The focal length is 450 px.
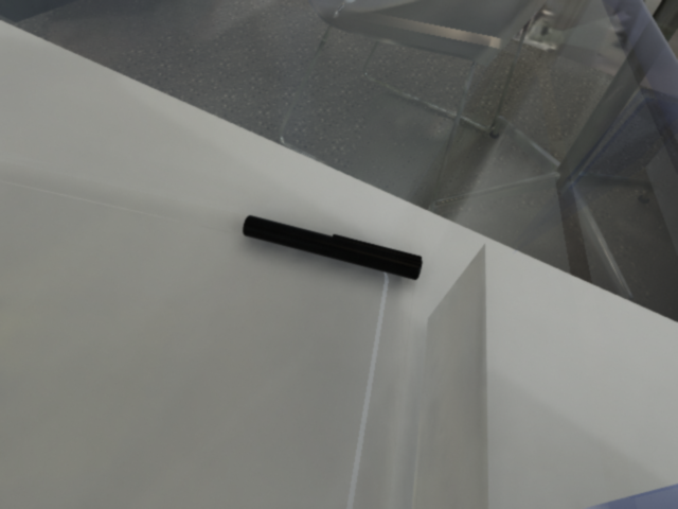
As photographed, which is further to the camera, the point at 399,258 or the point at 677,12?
the point at 677,12

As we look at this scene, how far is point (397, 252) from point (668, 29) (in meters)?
1.055

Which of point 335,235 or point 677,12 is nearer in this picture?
point 335,235

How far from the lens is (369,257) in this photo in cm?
18.3

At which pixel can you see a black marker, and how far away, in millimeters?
(413, 267), 182 millimeters

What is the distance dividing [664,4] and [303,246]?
1070 mm

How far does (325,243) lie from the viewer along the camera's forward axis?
185 millimetres

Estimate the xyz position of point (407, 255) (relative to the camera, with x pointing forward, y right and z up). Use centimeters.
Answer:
(18.4, 2.8, 0.0)

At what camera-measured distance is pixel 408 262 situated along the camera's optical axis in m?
0.183

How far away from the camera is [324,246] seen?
18.5 centimetres

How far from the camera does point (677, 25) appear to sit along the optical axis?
0.899m

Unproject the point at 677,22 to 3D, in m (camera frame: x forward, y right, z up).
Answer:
(0.892, 0.666, 0.456)

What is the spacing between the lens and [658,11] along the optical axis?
0.899 meters

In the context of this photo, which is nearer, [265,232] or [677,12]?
[265,232]

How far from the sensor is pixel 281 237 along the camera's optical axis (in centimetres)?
18.6

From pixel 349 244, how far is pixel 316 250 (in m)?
0.014

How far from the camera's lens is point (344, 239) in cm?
18.6
